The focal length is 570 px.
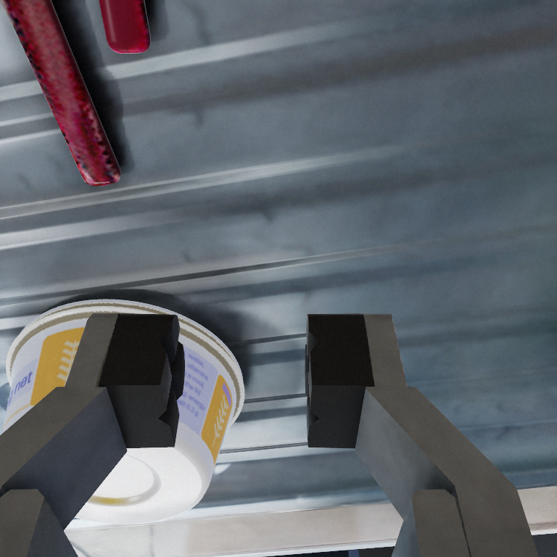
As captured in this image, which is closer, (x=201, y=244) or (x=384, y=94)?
(x=384, y=94)

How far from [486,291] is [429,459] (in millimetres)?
175

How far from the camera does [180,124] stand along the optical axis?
0.189 m

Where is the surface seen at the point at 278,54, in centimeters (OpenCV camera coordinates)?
(0.0, -6.9, 17.5)

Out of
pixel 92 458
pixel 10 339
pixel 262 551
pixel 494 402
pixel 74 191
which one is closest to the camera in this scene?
pixel 92 458

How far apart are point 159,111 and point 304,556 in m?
0.351

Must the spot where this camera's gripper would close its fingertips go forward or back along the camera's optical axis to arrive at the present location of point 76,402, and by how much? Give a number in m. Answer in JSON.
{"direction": "back", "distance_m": 0.023}

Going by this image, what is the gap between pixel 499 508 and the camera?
71 mm

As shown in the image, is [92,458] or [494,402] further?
[494,402]

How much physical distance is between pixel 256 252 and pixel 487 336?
0.112 m

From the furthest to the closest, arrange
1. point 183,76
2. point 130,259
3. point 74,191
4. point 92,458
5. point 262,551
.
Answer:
point 262,551 → point 130,259 → point 74,191 → point 183,76 → point 92,458

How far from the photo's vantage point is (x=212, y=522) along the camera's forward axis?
350 mm

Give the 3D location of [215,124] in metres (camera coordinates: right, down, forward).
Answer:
(-0.021, -0.051, 0.189)

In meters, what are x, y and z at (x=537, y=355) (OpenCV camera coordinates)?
(0.119, 0.035, 0.264)

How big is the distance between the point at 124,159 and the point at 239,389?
0.122 m

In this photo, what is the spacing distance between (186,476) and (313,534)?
0.159 meters

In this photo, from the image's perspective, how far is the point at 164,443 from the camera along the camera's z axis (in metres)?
0.098

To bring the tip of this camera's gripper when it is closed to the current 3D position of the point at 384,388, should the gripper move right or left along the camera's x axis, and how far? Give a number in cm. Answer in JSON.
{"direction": "right", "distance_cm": 2.2}

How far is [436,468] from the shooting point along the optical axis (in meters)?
0.076

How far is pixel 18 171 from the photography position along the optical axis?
7.96 inches

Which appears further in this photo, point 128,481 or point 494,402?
point 494,402

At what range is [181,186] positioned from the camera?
20.7 cm

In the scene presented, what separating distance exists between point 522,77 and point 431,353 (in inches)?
5.11

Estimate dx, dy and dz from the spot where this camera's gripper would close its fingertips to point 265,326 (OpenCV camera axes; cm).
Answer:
(0.0, 1.1, 14.7)

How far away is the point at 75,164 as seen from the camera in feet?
0.656

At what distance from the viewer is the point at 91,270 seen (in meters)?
0.233

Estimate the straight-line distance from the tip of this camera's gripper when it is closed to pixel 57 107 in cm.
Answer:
11.1
